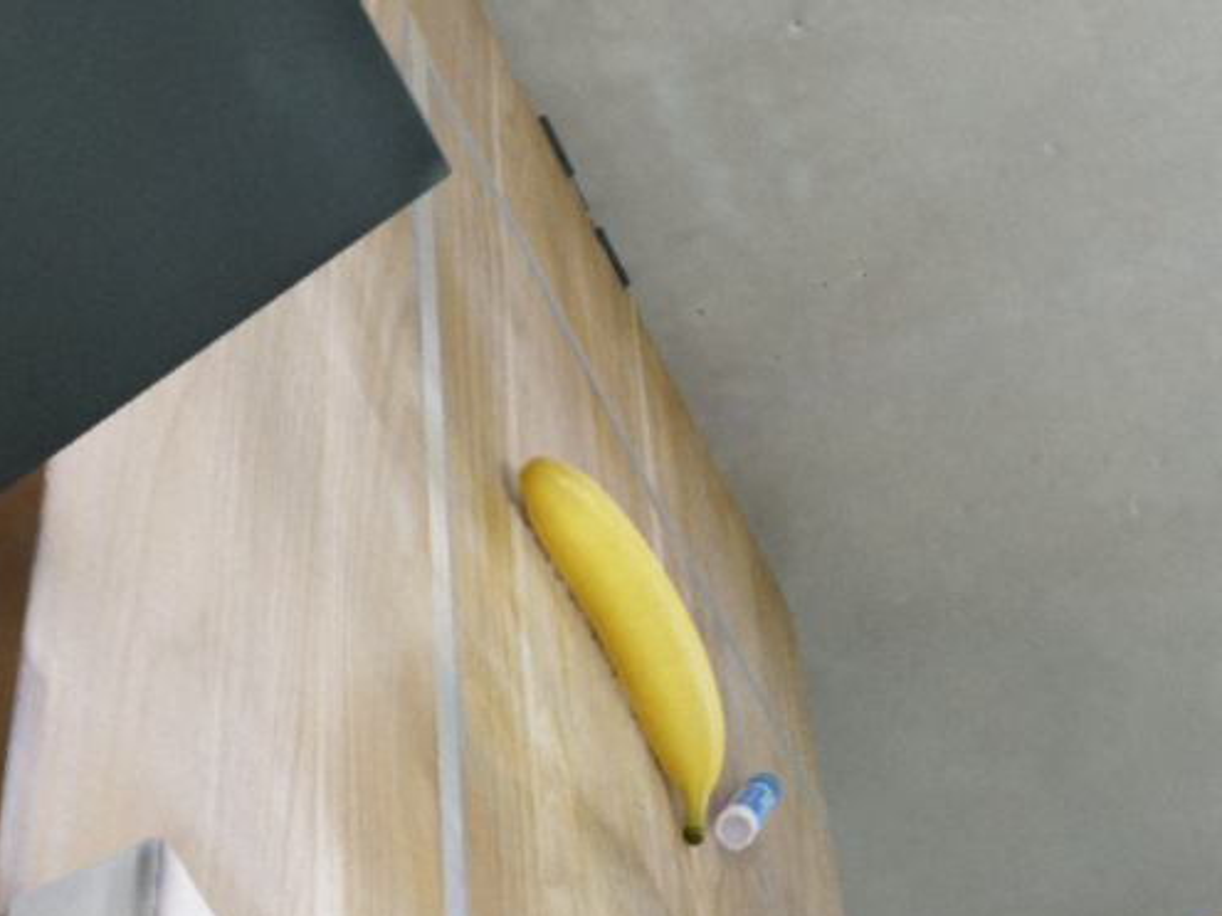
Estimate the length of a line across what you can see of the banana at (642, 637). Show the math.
Physical size ≈ 3.7 cm
Opposite edges: (610, 654), (688, 616)
Apparent size = sqrt((688 - 610)^2 + (654 - 616)^2) = 87 px
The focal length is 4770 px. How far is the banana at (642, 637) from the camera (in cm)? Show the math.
Depth = focal length * physical size / apparent size = 4770 * 3.7 / 87 = 202.9 cm
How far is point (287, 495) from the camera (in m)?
1.602
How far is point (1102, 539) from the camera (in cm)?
261.1
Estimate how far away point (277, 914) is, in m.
1.378
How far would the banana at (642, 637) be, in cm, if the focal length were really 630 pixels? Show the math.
Depth = focal length * physical size / apparent size = 630 * 3.7 / 87 = 26.8 cm
